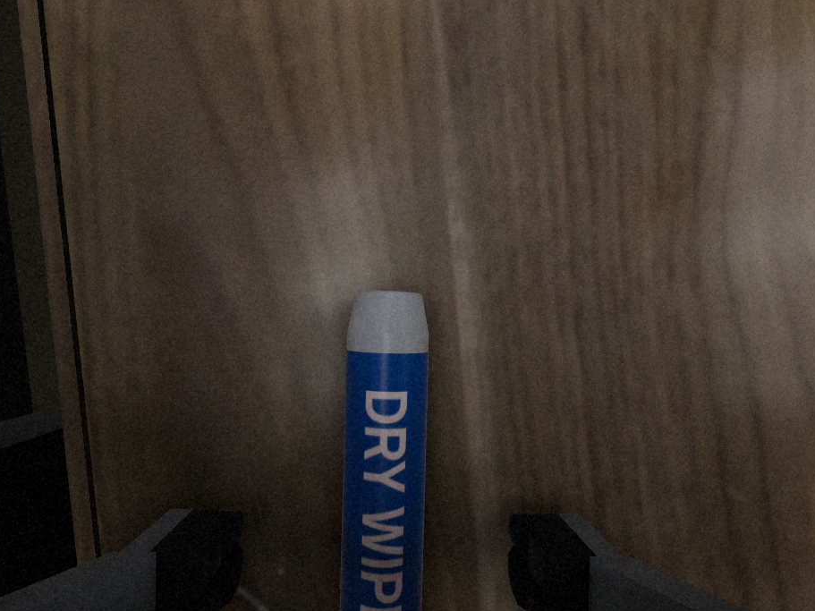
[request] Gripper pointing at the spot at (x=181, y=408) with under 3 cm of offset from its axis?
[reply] No.
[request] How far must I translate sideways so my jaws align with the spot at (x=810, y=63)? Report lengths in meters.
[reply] 0.110 m to the right.
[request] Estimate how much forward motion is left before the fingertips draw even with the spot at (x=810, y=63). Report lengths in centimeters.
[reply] Approximately 0.9 cm.
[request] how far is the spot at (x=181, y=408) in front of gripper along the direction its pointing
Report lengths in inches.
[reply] Approximately 0.4 in.
